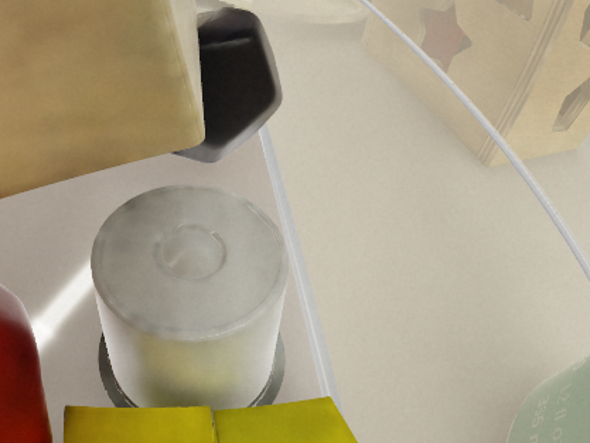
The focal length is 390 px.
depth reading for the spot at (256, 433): 65 mm
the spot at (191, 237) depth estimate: 71 mm
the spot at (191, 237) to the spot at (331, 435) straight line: 46 mm
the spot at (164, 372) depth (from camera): 63 mm
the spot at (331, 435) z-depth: 66 mm
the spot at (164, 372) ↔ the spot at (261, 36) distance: 108 mm
